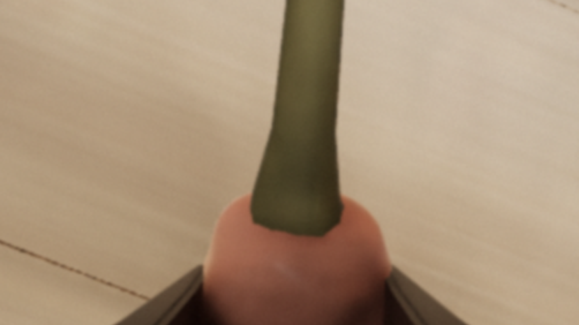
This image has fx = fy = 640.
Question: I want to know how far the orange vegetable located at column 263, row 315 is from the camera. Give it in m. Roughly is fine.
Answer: Roughly 0.10 meters

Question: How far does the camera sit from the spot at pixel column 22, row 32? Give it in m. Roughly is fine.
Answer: Roughly 0.22 meters

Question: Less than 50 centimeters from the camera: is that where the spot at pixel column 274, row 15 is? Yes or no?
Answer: Yes

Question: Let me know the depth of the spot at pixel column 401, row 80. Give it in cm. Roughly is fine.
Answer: Roughly 21 centimeters

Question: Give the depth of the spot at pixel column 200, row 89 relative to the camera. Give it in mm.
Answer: Roughly 218 millimeters

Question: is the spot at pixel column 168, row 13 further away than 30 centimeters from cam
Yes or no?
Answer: No

